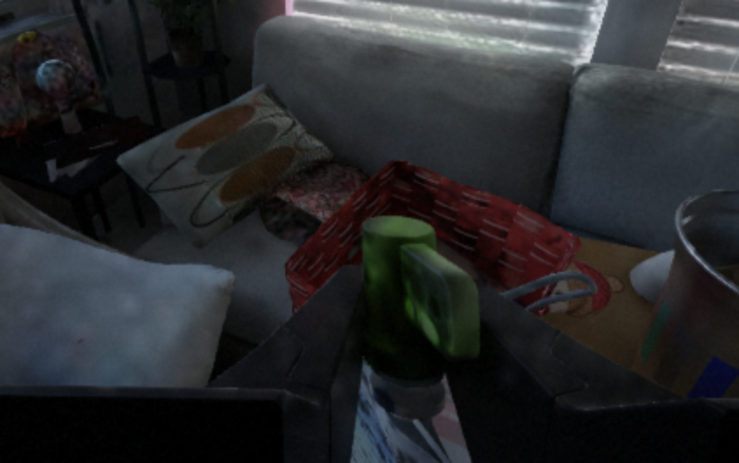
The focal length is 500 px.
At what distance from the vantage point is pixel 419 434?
10.0 centimetres

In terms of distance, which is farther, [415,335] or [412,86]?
[412,86]

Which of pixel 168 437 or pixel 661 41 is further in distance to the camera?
pixel 661 41

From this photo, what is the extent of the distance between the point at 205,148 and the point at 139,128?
9.93 inches

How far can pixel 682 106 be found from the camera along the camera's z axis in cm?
108.0

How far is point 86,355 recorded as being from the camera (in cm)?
82.7

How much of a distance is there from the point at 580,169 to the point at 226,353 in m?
0.934

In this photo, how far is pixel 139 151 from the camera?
106.0 cm

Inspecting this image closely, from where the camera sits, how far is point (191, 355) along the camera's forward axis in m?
0.846

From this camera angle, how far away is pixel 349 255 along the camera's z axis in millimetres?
331

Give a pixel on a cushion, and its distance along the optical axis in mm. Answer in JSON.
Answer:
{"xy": [186, 158], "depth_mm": 1106}

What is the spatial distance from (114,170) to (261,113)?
0.397 m

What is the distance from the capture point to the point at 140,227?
181.2 cm

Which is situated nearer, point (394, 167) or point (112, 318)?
point (394, 167)

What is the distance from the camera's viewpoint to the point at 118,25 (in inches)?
60.49

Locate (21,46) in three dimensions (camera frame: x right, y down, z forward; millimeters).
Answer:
(-929, -492, 1228)

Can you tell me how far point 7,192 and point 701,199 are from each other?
128.0cm

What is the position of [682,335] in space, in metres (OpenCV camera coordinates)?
(0.154, 0.049, 0.268)
